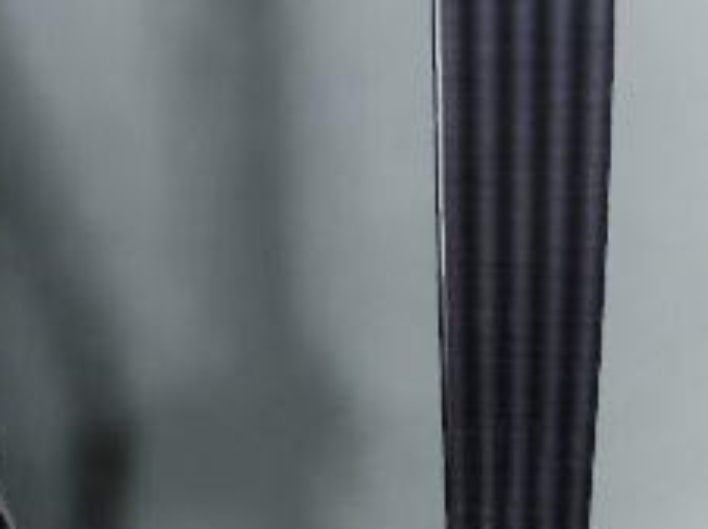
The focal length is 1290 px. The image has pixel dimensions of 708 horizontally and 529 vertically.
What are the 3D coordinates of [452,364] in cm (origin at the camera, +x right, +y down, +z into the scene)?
(0.8, 0.8, 10.1)

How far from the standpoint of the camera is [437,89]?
3.53 inches

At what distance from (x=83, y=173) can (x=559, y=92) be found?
0.090 meters

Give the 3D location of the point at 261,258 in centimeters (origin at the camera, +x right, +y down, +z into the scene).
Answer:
(-1.2, -0.1, 16.9)

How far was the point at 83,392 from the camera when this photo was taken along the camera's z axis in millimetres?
183

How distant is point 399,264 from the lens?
0.548 feet

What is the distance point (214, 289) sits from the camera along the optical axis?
0.564 feet

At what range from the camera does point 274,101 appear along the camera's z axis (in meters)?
0.157

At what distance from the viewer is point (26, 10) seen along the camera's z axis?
0.505 ft

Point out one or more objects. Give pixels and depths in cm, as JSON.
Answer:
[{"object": "knife", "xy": [490, 117], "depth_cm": 9.0}]

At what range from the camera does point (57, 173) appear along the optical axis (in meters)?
0.165

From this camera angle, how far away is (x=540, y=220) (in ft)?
0.306
